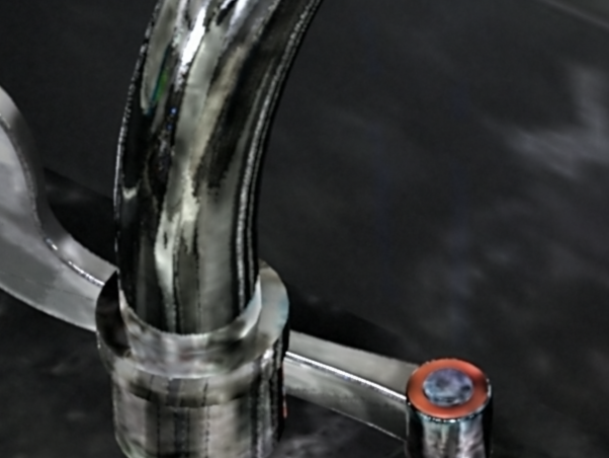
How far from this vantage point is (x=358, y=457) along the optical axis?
750mm

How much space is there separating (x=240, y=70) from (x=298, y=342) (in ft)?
0.786

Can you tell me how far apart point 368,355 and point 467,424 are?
0.022 meters

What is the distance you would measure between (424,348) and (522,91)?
3.26 inches

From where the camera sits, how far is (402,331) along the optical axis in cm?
77.2

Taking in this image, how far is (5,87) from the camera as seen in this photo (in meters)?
0.802

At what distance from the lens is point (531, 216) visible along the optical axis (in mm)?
725

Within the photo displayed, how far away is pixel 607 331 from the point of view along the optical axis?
73.2 cm

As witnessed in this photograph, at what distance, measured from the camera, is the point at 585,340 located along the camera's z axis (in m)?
0.738

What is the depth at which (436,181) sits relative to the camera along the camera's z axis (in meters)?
0.736

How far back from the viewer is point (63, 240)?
685 millimetres

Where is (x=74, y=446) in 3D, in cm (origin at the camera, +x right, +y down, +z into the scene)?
(-4.4, 4.1, 75.5)

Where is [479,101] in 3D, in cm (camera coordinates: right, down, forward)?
(3.1, -2.3, 71.3)

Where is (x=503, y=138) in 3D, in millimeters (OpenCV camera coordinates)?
(36, -16, 716)

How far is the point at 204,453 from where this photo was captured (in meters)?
0.475
